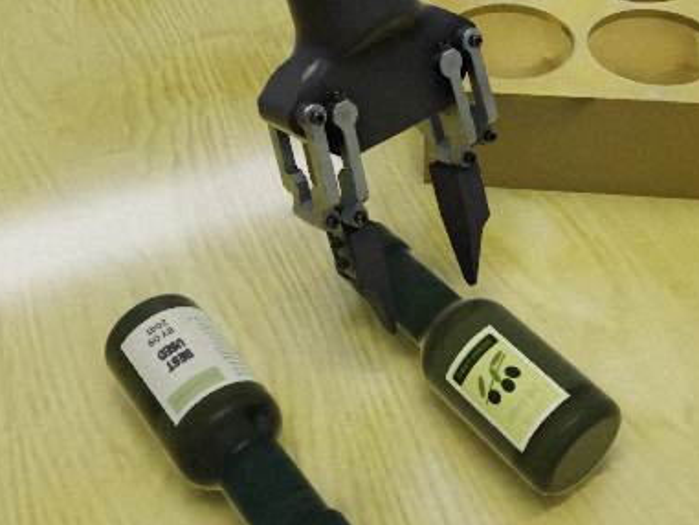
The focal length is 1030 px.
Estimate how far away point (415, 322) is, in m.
0.44
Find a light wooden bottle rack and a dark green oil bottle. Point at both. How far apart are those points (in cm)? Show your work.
Light wooden bottle rack: at (604, 0), depth ≈ 56.3 cm
Dark green oil bottle: at (532, 390), depth ≈ 39.6 cm
Difference in the image plane ≈ 19.4 cm
Depth difference = 56.3 − 39.6 = 16.7 cm
Distance = √(difference in the image plane² + depth difference²) = √(19.4² + 16.7²) = 25.6 cm
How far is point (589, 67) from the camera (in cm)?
51.9
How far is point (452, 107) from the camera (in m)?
0.42
